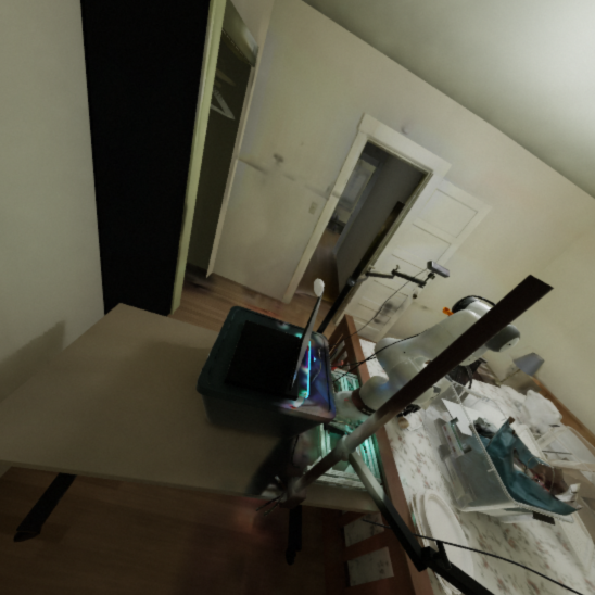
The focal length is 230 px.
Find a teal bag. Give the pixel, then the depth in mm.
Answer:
(536, 486), 779 mm

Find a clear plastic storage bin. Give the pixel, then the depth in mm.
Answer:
[454, 459], 975 mm

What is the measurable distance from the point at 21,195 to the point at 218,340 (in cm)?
72.8

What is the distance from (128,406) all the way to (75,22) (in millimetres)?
1134

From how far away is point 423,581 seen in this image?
0.57m

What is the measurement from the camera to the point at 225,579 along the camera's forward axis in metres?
1.02

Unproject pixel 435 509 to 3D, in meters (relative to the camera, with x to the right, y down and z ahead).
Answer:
(0.547, 0.832, 0.811)

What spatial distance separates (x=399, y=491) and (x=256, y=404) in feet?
1.99

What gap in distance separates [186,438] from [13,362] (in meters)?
0.79

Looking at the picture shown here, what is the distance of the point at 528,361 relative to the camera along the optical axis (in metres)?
2.08

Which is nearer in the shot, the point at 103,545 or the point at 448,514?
the point at 448,514

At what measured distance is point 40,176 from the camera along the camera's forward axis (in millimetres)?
787

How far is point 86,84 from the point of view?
32.14 inches

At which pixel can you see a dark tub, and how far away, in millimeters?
(270, 414), 690 millimeters

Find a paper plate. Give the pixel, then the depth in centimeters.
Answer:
[439,516], 79.8 centimeters

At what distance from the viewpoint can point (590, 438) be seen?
1.65 meters

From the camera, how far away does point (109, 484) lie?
3.774ft

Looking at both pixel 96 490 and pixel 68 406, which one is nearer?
pixel 68 406

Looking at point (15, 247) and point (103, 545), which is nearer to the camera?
point (15, 247)

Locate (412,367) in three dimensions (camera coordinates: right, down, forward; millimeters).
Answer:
(392, 241, 730)

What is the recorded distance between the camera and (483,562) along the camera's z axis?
0.76m
